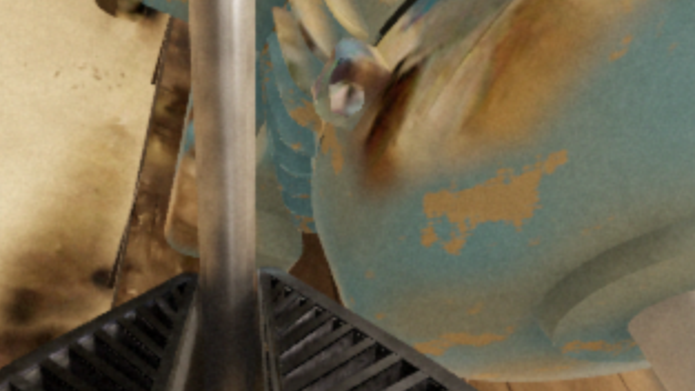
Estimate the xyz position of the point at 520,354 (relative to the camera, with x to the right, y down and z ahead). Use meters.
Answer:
(0.079, 0.080, 0.230)

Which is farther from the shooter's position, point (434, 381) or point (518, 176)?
point (518, 176)

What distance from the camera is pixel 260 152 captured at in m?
0.278

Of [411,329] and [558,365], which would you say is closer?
[411,329]

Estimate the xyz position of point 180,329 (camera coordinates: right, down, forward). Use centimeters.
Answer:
(-2.1, 1.7, 4.8)

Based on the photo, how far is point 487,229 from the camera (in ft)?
0.529

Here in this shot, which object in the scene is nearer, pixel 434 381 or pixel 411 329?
pixel 434 381

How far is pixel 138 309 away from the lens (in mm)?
51

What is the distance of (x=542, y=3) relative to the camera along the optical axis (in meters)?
0.135

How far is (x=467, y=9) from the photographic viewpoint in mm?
149

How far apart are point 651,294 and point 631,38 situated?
0.095 metres

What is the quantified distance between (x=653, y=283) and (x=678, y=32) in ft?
0.280

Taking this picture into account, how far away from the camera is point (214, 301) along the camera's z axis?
0.056 meters

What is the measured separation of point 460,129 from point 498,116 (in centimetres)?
1.0

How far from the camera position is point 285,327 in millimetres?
50

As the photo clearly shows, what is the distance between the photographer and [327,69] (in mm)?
166

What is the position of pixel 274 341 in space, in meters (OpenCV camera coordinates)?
(-0.009, 0.017, 0.047)

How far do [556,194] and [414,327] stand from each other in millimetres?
91

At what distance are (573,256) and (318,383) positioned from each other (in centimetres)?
15.2

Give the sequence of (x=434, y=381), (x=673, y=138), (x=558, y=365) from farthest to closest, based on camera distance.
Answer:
1. (x=558, y=365)
2. (x=673, y=138)
3. (x=434, y=381)

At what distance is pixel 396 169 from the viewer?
0.153m

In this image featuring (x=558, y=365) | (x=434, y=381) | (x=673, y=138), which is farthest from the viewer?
(x=558, y=365)
